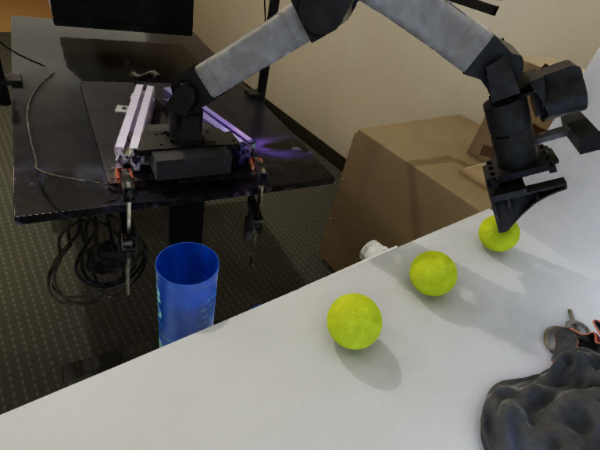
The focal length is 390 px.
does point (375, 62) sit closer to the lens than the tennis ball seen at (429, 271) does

No.

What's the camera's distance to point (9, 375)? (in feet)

Approximately 3.7 ft.

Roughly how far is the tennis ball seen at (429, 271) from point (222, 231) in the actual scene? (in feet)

Approximately 4.5 ft.

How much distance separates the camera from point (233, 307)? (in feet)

Approximately 4.8 ft.

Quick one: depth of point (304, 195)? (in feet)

Approximately 7.1 ft.

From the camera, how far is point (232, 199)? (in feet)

Approximately 6.5 ft.

